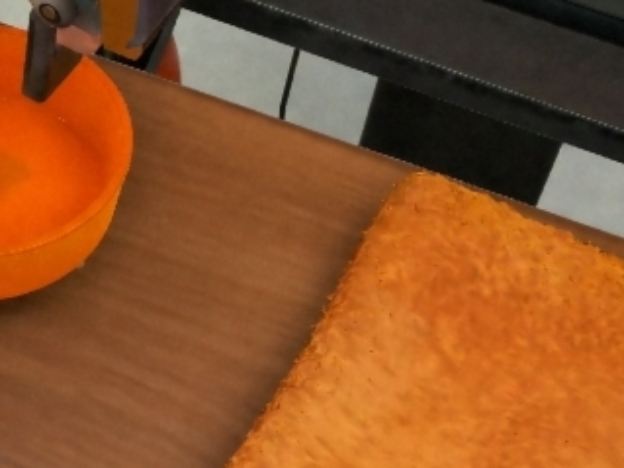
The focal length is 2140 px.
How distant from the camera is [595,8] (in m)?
0.76

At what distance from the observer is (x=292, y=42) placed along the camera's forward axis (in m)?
0.76

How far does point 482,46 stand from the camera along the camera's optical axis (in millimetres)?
753

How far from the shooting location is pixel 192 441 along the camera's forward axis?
59.5 centimetres

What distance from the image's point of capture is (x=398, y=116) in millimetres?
889

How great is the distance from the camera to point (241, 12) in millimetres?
753

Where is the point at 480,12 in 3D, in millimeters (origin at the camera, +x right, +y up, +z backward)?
(60, 79, -762)

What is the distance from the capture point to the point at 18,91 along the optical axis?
2.109 ft

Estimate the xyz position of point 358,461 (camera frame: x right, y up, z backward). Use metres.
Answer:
(0.012, -0.060, -0.574)

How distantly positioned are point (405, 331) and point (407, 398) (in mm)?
20

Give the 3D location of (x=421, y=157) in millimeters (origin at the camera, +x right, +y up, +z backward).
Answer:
(46, 32, -906)

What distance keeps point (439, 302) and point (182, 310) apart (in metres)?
0.07

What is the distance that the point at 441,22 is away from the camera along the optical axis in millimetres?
756

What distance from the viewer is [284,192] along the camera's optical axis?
2.124ft

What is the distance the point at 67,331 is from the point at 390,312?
0.302 feet

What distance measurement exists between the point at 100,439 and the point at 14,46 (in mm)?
124
